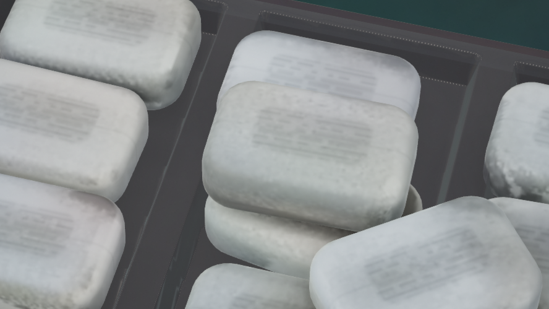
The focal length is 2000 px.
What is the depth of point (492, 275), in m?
0.827
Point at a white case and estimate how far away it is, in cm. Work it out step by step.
Position in the image: (271, 130)
Edges: (207, 137), (412, 175)
Size in pixels = sqrt((412 - 207)^2 + (175 - 137)^2) = 208 px
True size: about 9.1 cm
Depth = focal length * true size / size in pixels = 2000 * 9.1 / 208 = 87.5 cm
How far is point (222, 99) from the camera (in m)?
0.889
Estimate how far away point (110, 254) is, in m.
0.868
